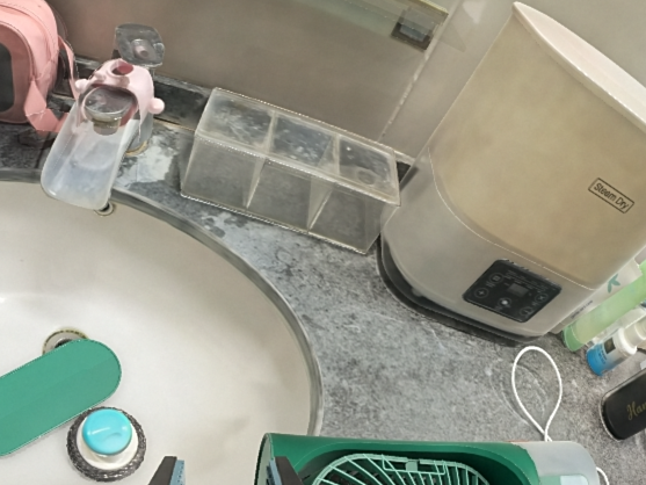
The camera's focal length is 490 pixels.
Query: I want to know how far the sterilizer at pixel (609, 190) is from the clear plastic box at pixel (249, 116).
(A) 0.176 meters
(B) 0.352 meters
Result: B
Query: is the camera less than 0.7 meters away from the black soap pump bottle at pixel (634, 395)
(A) No
(B) Yes
Result: B
Query: Where along the depth axis is the green rounded plate at pixel (66, 371), counting from the camera?
(A) 0.928 meters
(B) 1.744 meters
(C) 0.494 meters
Result: C
Query: Report the depth value at the sterilizer at pixel (609, 190).
(A) 0.066 meters
(B) 0.214 meters
(C) 0.119 meters
(D) 0.384 meters
Result: D
Query: For this photo, is pixel (610, 348) or the clear plastic box at pixel (249, 116) closer to the camera?
(A) the clear plastic box at pixel (249, 116)
(B) pixel (610, 348)
Result: A
Query: delta depth pixel (194, 245) vs the pink toiletry bag at pixel (14, 35)?
(A) 0.135 meters
(B) 0.091 meters
Result: A
Query: Ranking pixel (563, 240) and pixel (507, 367) by distance from the camera, which comes out farther?
(A) pixel (507, 367)
(B) pixel (563, 240)
Result: A
Query: Pixel (321, 304) and the green rounded plate at pixel (66, 371): distance?
(A) 0.792 meters
(B) 0.302 meters
(C) 0.186 meters
(D) 0.489 meters
Result: B
